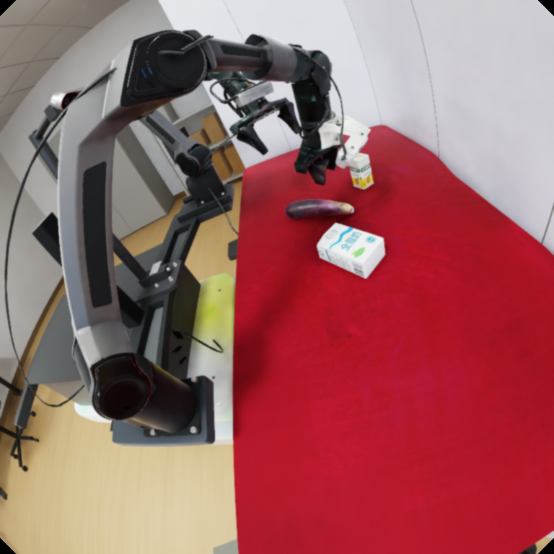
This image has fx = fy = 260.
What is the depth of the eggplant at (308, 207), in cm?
59.6
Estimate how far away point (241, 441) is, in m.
0.31
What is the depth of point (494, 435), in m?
0.19
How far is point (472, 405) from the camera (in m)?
0.23
